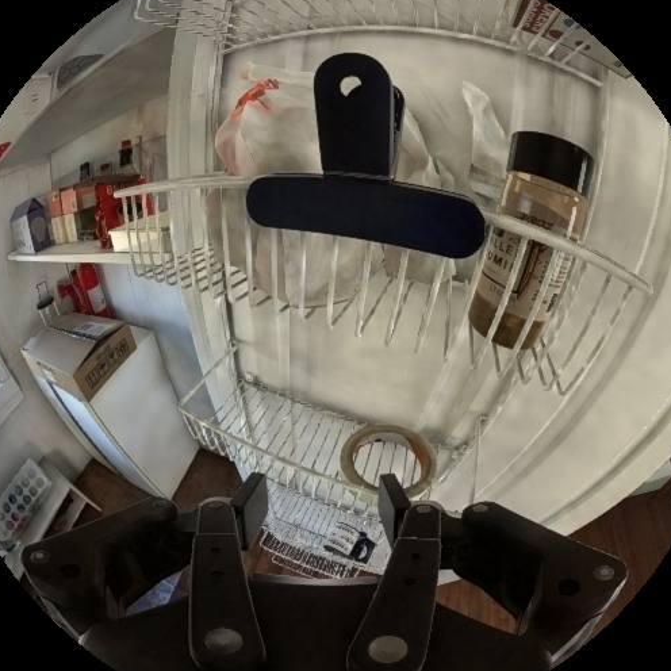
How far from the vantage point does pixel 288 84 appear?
105 millimetres

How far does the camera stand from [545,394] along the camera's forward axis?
8.47 inches

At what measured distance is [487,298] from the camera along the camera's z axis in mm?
118

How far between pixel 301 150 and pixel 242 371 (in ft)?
0.995

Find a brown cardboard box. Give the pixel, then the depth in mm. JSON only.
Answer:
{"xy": [102, 346], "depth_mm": 613}

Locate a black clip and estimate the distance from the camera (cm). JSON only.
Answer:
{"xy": [402, 211], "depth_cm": 7.6}

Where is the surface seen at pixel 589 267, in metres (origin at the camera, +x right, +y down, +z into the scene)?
(0.200, -0.054, 0.146)

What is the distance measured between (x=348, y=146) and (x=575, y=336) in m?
0.242

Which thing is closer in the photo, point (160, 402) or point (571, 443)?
point (571, 443)

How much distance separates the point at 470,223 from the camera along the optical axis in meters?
0.070

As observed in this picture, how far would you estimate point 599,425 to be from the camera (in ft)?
0.674

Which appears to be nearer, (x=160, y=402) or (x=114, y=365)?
(x=114, y=365)

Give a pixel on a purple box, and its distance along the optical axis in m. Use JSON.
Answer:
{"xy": [39, 237], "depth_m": 0.440}

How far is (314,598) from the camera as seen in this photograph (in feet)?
0.126

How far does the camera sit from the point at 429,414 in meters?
0.292

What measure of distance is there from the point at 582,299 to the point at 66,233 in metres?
1.035

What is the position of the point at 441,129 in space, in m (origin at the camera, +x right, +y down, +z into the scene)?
(0.075, -0.146, 0.145)

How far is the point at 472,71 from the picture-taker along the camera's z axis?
0.362 feet

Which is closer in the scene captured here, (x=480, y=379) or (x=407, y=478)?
(x=480, y=379)

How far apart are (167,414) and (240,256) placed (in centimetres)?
118.8
